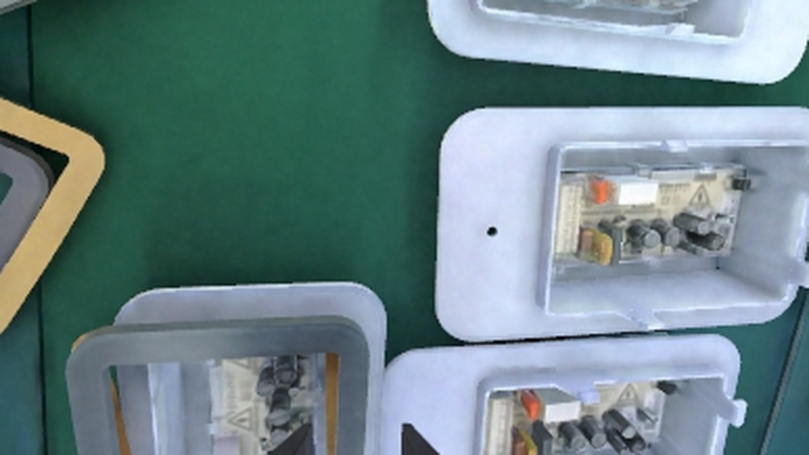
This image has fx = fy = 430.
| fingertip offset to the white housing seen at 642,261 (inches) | right: 6; up: 2; forward: 3 |
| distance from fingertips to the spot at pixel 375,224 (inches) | 3 |
